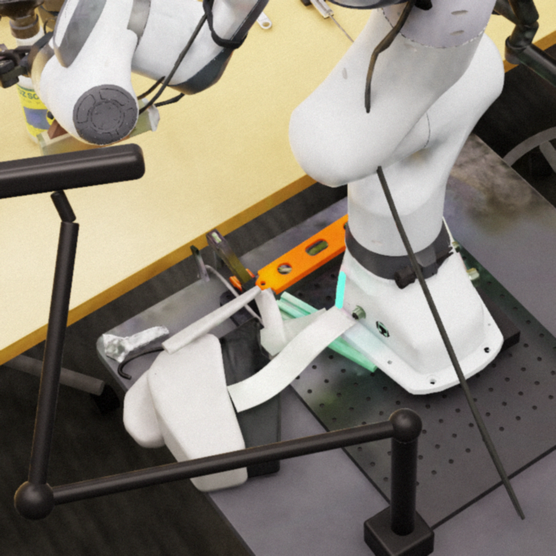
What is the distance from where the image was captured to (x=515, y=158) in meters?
3.110

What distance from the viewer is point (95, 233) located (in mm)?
2051

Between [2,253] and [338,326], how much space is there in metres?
0.463

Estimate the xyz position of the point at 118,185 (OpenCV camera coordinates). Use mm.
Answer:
(-214, -123, 2100)

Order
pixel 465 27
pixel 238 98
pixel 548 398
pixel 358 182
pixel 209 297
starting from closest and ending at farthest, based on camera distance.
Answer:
pixel 465 27, pixel 358 182, pixel 548 398, pixel 209 297, pixel 238 98

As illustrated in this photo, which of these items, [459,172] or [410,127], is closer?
[410,127]

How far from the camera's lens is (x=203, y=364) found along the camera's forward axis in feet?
6.106

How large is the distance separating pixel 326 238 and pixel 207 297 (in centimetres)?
17.2

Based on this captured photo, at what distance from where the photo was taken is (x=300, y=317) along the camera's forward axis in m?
1.928

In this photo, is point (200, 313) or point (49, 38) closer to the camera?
point (49, 38)

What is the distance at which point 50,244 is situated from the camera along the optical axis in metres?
2.044

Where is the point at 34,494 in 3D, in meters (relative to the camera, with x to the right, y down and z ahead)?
(-0.231, 0.206, 1.490)

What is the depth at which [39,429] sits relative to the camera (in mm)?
1498

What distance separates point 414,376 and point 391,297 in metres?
0.103

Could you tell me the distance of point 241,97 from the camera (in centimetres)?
218.7

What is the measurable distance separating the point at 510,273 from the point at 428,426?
0.869 feet

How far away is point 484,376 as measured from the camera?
1919 mm
